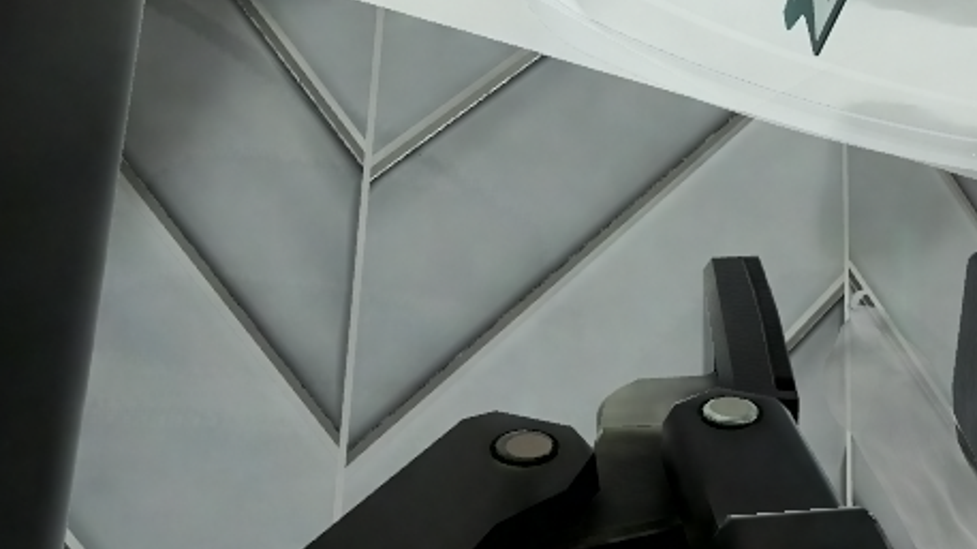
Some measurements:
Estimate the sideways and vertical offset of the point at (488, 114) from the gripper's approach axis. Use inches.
2.3 to the left, 1.3 down
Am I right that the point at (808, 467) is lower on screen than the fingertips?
yes
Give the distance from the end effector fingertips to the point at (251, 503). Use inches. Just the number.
6.9
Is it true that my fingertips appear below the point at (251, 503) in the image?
no
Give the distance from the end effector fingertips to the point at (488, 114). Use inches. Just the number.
7.9
